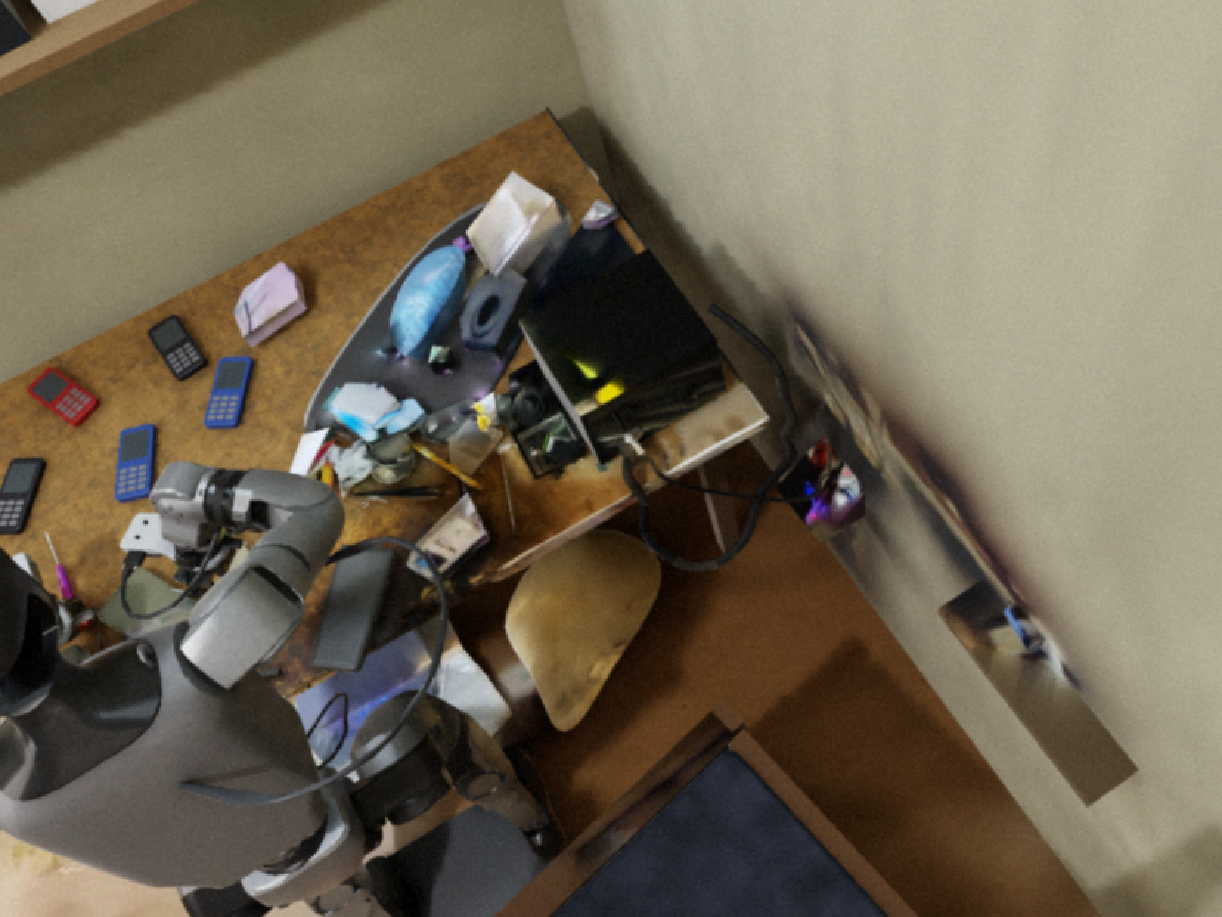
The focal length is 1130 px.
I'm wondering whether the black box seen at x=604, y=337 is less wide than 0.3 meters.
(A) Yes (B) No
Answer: A
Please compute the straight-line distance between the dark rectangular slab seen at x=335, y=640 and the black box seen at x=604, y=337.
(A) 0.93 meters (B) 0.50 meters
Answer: B
